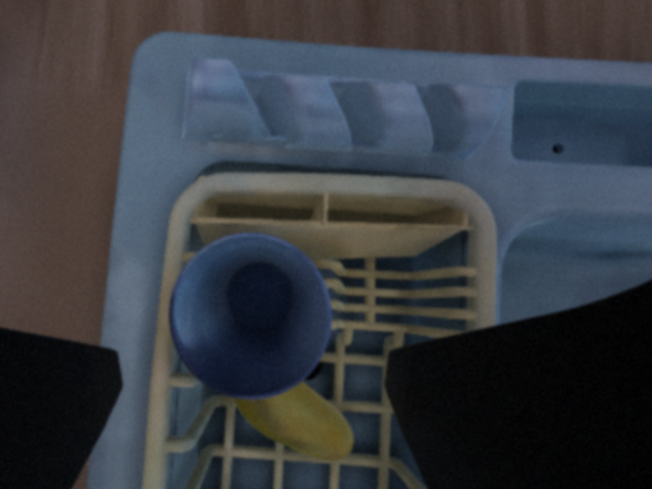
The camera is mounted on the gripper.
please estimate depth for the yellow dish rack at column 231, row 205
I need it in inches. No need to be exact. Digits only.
7
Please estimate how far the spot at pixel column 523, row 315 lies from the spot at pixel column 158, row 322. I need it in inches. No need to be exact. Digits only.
8
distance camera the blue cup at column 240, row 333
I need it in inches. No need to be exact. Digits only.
7
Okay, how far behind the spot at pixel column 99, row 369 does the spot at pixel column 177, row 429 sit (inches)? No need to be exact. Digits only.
3
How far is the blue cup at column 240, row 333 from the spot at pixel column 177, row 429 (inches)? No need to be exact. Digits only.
2
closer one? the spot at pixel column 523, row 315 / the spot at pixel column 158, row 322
spot at pixel column 158, row 322
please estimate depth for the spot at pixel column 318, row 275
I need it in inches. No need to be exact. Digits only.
5
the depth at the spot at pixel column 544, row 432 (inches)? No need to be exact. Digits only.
2
